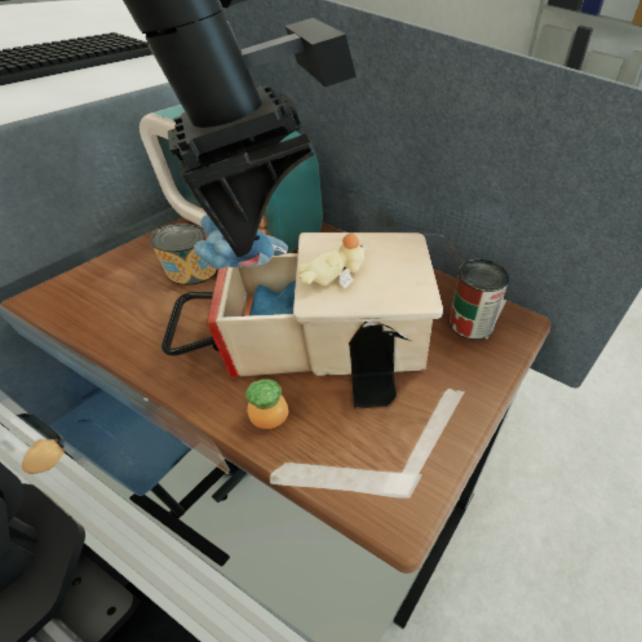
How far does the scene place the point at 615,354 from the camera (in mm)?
1211

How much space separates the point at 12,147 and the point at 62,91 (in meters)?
0.399

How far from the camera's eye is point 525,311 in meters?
0.515

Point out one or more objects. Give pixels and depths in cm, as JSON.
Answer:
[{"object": "black keyboard", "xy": [100, 52], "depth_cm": 111.1}, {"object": "drawer", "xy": [256, 355], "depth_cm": 46.6}, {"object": "cream box", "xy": [389, 275], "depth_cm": 43.9}, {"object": "blue stuffed animal", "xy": [220, 260], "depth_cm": 41.9}, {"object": "yellow stuffed duck", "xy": [331, 266], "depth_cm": 42.2}]

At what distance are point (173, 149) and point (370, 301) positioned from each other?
0.627 ft

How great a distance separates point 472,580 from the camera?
0.786 m

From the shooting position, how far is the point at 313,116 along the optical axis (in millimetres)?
629

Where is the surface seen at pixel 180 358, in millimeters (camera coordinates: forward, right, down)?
(523, -134, 55)

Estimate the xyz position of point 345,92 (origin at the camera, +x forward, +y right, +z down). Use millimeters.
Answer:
(570, 60, -278)

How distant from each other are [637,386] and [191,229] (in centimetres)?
138.0

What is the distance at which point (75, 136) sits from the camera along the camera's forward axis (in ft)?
2.285

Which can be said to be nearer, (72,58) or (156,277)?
(156,277)

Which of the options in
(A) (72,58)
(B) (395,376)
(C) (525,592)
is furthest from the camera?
(A) (72,58)

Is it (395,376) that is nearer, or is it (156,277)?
(395,376)

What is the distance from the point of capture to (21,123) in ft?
2.164

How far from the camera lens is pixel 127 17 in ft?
4.730

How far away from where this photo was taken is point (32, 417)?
47.3 cm

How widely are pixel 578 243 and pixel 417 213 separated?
22.8 cm
